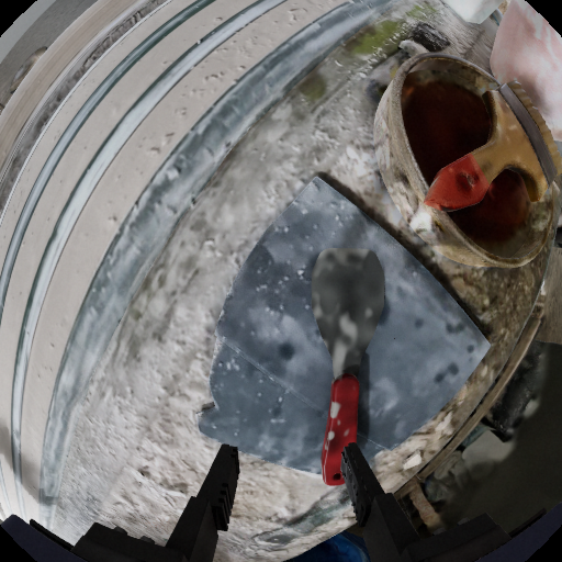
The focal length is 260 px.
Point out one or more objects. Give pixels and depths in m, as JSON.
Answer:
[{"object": "dark grey slate tile", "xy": [268, 301], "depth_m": 0.168}, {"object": "paint brush", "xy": [465, 180], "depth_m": 0.113}, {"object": "small hand scraper", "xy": [345, 323], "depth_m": 0.163}]

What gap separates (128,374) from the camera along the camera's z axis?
0.175m

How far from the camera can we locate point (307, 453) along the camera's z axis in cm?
17.5

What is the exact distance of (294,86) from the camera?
0.164m

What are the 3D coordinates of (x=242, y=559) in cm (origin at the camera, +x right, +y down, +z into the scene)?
(-5.2, 36.9, 19.2)

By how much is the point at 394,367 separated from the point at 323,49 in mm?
270

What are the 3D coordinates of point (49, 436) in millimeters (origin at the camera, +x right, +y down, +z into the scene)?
(-261, 175, 166)

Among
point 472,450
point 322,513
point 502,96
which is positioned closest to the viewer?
point 502,96

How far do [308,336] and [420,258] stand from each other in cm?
10.3

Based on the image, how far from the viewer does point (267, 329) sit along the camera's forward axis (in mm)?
169

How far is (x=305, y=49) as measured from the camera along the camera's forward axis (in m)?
0.152

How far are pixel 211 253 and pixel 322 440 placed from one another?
167 mm

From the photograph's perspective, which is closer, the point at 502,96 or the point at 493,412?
the point at 502,96

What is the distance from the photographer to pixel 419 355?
0.553ft

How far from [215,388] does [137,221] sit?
0.432 ft

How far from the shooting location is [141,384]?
174mm

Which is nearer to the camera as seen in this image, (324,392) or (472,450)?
(324,392)

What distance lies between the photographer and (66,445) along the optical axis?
17.8 centimetres
